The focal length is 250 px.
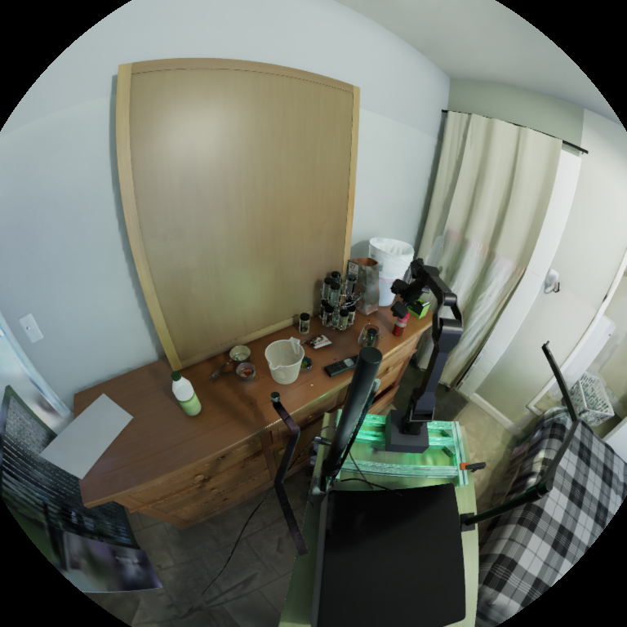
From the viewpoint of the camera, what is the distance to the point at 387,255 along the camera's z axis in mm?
1126

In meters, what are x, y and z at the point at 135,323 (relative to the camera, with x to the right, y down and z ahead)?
(-0.692, 0.040, 0.803)

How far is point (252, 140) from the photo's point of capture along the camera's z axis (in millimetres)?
653

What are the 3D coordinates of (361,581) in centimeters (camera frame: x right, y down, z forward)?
(10.5, 59.1, 31.3)

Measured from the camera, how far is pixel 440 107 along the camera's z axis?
114.2 cm

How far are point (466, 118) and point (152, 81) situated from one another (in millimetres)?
1700

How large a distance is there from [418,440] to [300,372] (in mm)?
501

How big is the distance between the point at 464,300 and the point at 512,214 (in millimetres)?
708

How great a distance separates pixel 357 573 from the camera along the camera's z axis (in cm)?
33.1

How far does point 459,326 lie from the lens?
1.915 feet

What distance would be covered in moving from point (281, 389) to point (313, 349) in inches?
9.61

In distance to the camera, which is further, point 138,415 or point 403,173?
point 403,173

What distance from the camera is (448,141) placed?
3.977 ft

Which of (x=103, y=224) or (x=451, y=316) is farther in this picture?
(x=451, y=316)

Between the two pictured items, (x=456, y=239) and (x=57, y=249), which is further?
(x=456, y=239)

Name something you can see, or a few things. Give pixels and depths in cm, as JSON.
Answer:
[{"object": "laundry basket", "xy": [583, 396], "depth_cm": 106.8}, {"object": "plastic measuring jug", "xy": [291, 358], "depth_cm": 93.9}, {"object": "large rectangular panel", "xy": [193, 171], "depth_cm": 59.6}]

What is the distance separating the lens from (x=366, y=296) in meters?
1.212

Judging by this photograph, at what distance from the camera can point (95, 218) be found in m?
0.530
